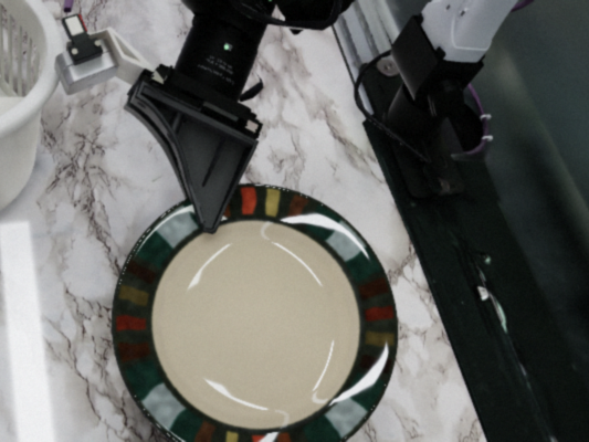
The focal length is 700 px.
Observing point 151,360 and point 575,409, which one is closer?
point 151,360

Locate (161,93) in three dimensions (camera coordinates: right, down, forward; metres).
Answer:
(-0.099, -0.095, 0.520)

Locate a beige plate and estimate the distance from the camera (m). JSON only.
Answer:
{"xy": [192, 348], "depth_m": 0.531}

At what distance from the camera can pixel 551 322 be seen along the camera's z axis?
2.411 feet

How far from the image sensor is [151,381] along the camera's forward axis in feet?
1.64

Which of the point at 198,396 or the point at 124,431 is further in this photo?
the point at 124,431

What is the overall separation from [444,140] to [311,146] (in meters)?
0.17

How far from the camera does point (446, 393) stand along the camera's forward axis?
665 mm

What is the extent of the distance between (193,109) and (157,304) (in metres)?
0.15

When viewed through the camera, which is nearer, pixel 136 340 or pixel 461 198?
pixel 136 340

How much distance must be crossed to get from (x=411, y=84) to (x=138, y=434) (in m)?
0.43

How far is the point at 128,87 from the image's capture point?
2.523ft

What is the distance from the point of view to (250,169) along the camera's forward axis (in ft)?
2.46

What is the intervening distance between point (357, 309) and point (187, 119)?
0.662 feet

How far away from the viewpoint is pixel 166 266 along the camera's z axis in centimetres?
53.6

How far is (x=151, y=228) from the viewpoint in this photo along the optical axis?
0.54 m

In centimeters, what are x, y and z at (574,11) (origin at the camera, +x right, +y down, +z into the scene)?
(41.7, -31.2, 104.1)

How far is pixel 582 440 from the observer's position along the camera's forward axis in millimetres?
671
